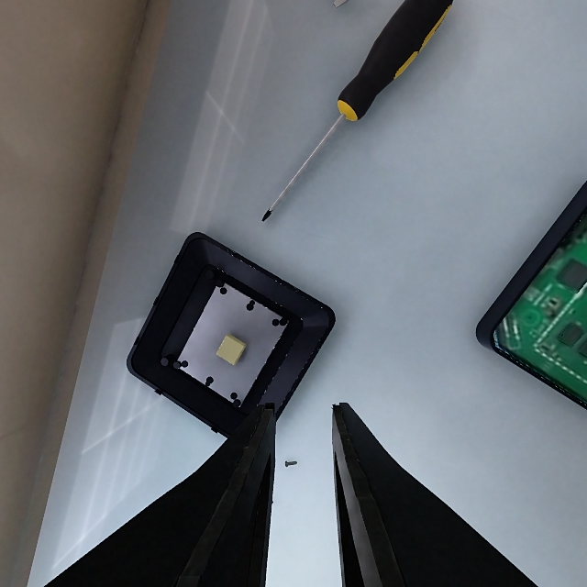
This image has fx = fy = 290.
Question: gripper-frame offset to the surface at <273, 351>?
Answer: Left: 2.0 cm, down: 3.3 cm and forward: 9.0 cm.

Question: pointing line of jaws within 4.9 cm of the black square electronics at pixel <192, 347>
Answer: No.

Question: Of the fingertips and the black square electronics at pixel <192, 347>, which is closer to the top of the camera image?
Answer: The black square electronics at pixel <192, 347>.

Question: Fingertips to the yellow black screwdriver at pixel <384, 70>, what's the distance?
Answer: 17.5 cm.

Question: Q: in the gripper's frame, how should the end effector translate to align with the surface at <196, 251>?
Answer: Left: 7.1 cm and up: 2.8 cm.

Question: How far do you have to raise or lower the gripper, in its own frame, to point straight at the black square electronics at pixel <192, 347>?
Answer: Down: 3.1 cm.

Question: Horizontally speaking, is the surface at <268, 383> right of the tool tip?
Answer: No.

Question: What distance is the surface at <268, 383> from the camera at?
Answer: 19.0 cm.

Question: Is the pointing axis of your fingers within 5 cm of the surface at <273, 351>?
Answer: Yes.

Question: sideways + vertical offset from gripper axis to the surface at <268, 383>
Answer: Left: 2.4 cm and down: 5.3 cm.

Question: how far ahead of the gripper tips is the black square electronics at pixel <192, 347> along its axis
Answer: 9.1 cm.

